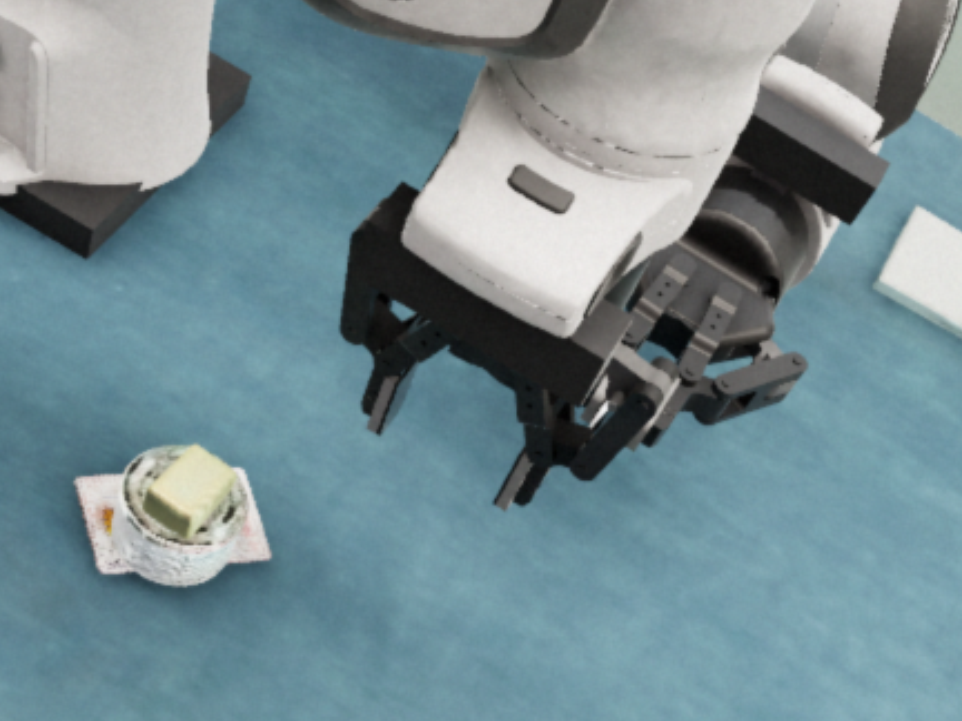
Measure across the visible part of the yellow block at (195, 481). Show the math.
Actual span ≈ 4.0 cm
Opposite edges: (161, 522), (215, 458)
Apparent span = √((215 − 161)² + (522 − 458)²) = 84 px
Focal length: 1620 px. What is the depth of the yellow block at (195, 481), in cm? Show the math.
Depth = focal length × actual span / apparent span = 1620 × 4.0 / 84 = 77.1 cm
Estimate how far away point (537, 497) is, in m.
0.860
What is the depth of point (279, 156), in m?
0.949
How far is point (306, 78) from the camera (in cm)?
99.6
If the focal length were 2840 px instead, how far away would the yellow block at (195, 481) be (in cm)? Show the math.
Depth = focal length × actual span / apparent span = 2840 × 4.0 / 84 = 135.2 cm
